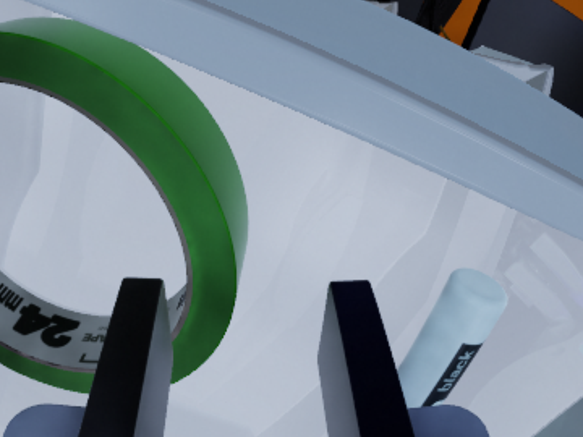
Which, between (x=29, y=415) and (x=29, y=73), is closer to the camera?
(x=29, y=415)

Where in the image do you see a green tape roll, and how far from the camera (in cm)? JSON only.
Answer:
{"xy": [47, 356], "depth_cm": 11.7}

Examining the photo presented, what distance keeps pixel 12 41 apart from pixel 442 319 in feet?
0.386

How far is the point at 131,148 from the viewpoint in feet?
0.282

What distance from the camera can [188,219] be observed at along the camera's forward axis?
0.093 meters

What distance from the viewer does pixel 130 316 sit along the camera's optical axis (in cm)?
7.0

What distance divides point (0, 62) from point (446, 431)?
0.322 ft

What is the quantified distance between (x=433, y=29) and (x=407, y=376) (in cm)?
99.1

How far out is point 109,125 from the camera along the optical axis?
8.4 cm

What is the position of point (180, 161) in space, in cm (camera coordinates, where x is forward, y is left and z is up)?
(8.7, 2.0, 1.1)

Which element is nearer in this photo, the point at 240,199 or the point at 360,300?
the point at 360,300

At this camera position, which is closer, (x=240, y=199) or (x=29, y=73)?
(x=29, y=73)

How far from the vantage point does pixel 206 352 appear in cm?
11.0

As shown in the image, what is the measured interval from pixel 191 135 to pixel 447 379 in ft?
0.305

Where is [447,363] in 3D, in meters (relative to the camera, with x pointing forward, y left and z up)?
(0.121, -0.042, -0.039)

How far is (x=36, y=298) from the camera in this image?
0.133m

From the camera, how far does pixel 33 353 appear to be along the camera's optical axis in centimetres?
11.6

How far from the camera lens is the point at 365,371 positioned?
0.065m
